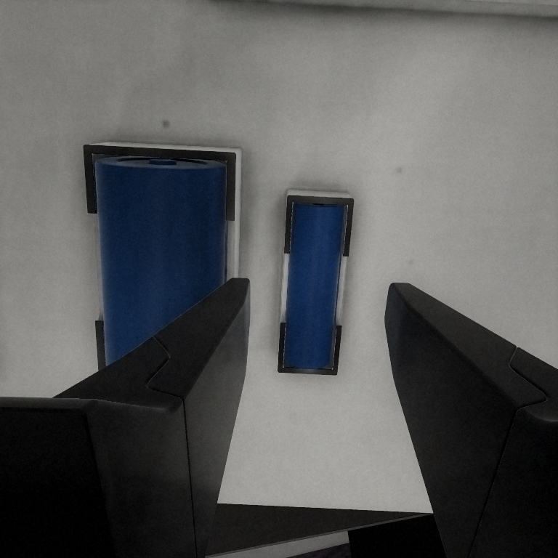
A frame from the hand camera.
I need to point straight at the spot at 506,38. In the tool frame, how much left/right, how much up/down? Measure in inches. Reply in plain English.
The sideways and vertical offset from the gripper's axis to the spot at 506,38 is 2.1 in right and 2.0 in up.
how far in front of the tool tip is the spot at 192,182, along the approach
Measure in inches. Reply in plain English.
The approach-axis offset between the TCP and the spot at 192,182 is 0.7 in.
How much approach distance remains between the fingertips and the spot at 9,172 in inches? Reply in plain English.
Counting only the direction the gripper points, the spot at 9,172 is ahead of the jaw tips by 1.9 in.
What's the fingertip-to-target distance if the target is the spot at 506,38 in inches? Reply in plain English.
Distance from the fingertips to the spot at 506,38: 3.6 in.
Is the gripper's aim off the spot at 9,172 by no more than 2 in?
no
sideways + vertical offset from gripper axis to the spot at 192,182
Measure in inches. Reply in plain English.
The lateral and vertical move bringing the gripper in line with the spot at 192,182 is 1.2 in left and 0.9 in up.
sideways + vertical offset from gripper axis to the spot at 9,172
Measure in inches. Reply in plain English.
Aligning the claw with the spot at 9,172 in the end effector's frame takes 3.5 in left and 0.6 in up.
